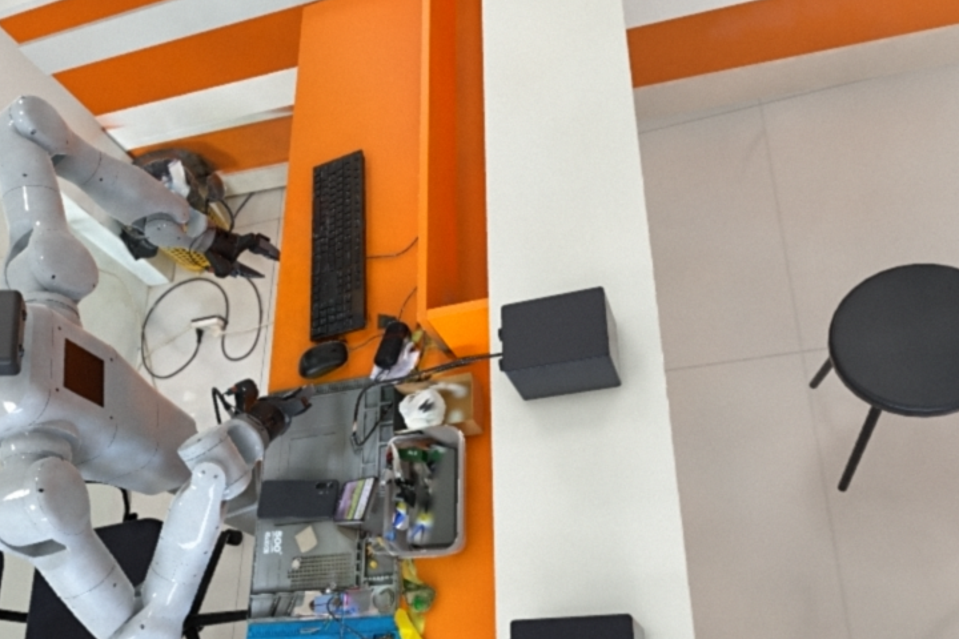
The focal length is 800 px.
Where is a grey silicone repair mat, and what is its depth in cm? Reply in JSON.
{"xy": [269, 581], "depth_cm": 145.2}
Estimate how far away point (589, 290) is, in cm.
111.1
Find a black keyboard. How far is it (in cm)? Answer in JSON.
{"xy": [336, 292], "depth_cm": 161.5}
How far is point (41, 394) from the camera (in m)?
1.13
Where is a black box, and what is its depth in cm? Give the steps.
Position in the image: (582, 326)
Opposite edges: (502, 352), (617, 335)
Size in the image = sqrt((617 - 502)**2 + (352 - 335)**2) = 116 px
Physical size ~ 17.3 cm
Distance from the camera = focal length * physical size / size in the image = 800 * 17.3 / 116 = 119.3 cm
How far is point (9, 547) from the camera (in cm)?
112.5
